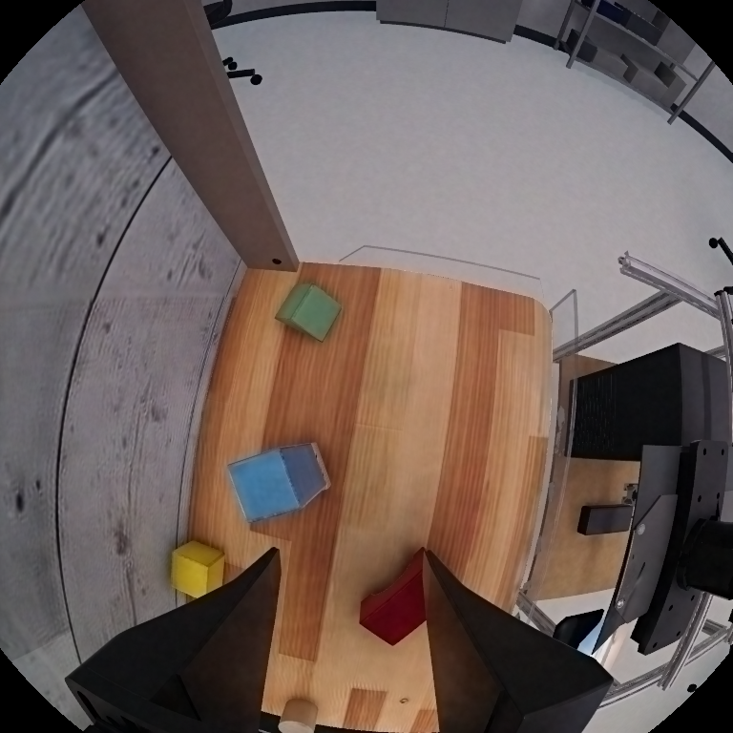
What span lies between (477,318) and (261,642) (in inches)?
8.68

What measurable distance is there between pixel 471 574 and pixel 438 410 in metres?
0.119

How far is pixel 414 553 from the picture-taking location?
18.3 cm

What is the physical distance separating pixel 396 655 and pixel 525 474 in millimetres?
165

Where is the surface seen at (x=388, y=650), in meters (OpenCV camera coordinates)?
(0.016, 0.206, 0.166)

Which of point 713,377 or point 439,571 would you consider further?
point 713,377

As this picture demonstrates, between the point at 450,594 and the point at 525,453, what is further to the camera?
the point at 525,453

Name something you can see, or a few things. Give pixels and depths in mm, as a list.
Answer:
- blue rectangular block [292,481]: 125 mm
- yellow cube [189,561]: 155 mm
- cylinder [305,718]: 131 mm
- green block [314,322]: 206 mm

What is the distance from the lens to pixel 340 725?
14.5 centimetres

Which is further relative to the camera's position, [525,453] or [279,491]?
[525,453]

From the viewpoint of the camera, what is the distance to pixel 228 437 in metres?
0.201

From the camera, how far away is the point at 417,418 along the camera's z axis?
20.2 centimetres

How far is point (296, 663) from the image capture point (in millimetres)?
163

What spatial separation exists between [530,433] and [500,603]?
0.129 meters

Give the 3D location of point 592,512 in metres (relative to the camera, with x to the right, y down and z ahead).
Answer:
(0.451, 0.291, 0.479)

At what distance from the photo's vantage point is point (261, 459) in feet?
0.413

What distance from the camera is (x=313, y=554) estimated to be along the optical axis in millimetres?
184

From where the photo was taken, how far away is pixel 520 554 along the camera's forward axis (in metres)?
0.180
